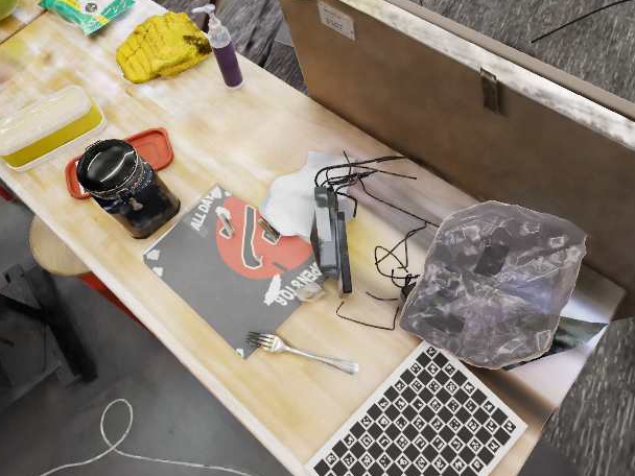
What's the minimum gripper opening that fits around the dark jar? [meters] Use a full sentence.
In reality, the dark jar is 0.113m wide.
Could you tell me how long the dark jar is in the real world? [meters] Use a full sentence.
The physical length of the dark jar comes to roughly 0.207m.
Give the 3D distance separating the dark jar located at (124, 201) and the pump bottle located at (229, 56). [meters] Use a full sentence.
The vector from the dark jar located at (124, 201) to the pump bottle located at (229, 56) has a length of 0.400m.
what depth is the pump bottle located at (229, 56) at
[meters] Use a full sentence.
Measured from the camera, the pump bottle located at (229, 56) is 0.980m away.
